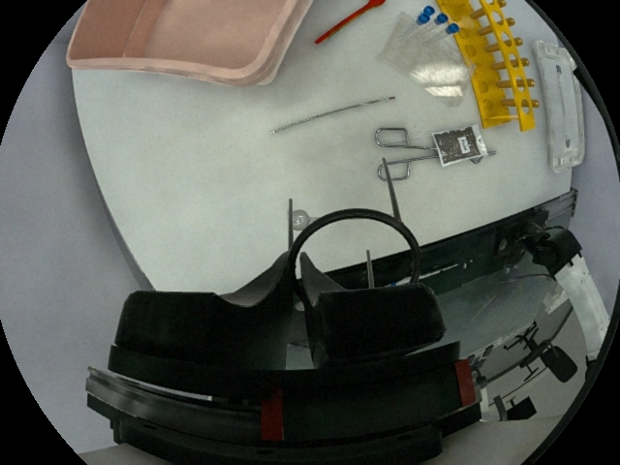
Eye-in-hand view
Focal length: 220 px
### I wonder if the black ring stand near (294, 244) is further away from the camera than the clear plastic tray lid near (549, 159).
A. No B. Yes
A. No

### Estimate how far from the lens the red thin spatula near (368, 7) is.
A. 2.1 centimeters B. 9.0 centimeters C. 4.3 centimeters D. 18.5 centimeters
D. 18.5 centimeters

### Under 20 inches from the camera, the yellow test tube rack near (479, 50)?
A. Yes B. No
A. Yes

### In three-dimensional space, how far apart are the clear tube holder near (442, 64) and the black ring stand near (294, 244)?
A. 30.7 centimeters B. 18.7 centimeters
A. 30.7 centimeters

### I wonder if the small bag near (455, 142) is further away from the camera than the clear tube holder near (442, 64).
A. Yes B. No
A. Yes

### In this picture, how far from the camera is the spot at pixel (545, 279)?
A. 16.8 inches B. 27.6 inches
A. 16.8 inches

